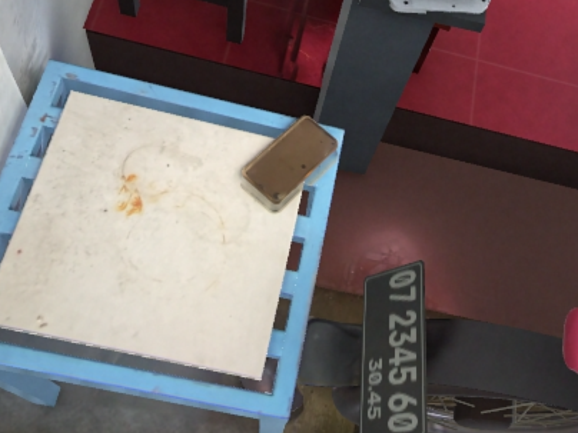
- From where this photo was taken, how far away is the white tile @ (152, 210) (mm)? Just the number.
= 1043
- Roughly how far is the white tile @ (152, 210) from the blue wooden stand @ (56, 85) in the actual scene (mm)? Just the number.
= 266
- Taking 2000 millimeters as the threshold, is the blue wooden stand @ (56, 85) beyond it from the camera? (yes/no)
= no
